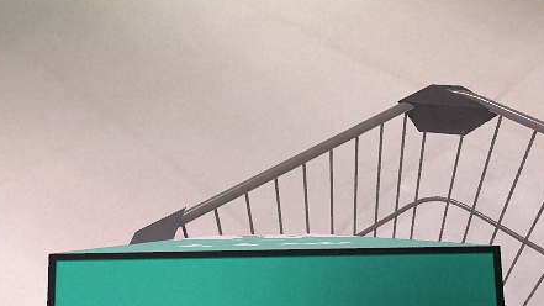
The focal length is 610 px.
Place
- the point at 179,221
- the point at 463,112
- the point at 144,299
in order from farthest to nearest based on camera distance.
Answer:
the point at 463,112
the point at 179,221
the point at 144,299

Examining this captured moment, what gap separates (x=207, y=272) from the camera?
0.072 m

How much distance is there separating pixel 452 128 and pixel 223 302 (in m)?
0.476

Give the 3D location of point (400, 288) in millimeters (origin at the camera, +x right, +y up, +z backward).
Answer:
(15, -16, -72)

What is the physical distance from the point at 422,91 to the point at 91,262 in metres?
0.457

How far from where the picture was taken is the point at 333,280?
7.2 cm

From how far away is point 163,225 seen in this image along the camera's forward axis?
0.407 metres

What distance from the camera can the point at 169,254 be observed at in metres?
0.072

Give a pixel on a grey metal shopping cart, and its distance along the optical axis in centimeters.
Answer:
[448, 115], 50.0 centimeters

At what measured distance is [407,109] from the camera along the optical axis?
1.616ft

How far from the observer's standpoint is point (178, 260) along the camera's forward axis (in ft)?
0.236

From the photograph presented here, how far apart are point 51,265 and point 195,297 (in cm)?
1.7

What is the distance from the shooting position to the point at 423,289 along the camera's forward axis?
0.072m

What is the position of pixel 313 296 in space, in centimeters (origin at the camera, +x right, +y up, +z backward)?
(0.5, -1.7, -7.2)

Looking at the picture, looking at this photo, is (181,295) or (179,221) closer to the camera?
(181,295)

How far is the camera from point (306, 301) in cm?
7.2

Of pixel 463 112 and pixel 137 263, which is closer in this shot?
pixel 137 263
